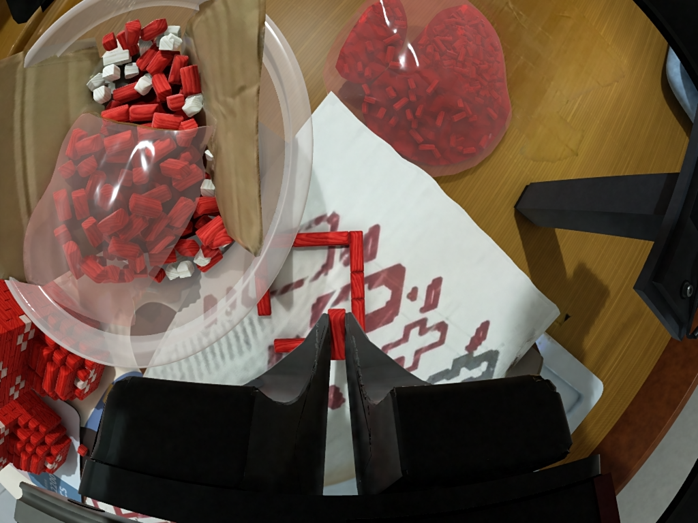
**Tell me the distance between the camera and the red block at pixel (190, 86). Round it.**
15 centimetres

**Which sits in front relative to the camera, the point at (550, 466) or the point at (62, 101)?**
the point at (62, 101)

**At what distance from the camera does the point at (33, 336) appear? Round it.**
15 centimetres

**Camera-wise, the point at (433, 332) or the point at (236, 178), which is closer?**
the point at (236, 178)

**Now find how far the point at (550, 466) is from the red block at pixel (190, 86). Round it.**
93 centimetres

**Depth estimate for the point at (540, 333), please. Round it.**
21 centimetres

**Depth estimate for the point at (59, 402), please. Round it.**
21 centimetres

**Any idea how far the point at (59, 402) is from the point at (433, 332)? Round it.**
30 centimetres

